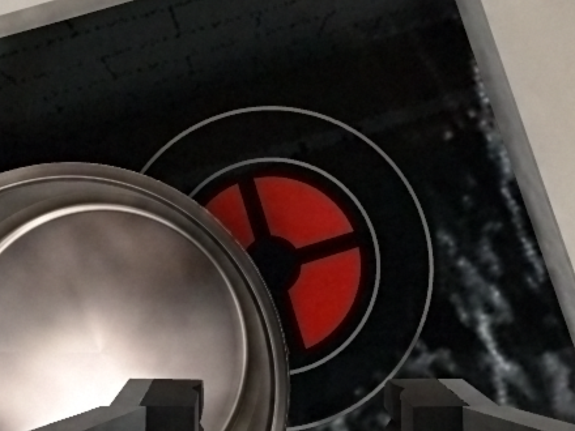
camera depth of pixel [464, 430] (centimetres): 8.5
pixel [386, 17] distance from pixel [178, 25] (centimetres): 6.0
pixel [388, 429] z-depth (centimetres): 10.1
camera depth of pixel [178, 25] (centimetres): 13.5
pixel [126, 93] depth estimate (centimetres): 13.4
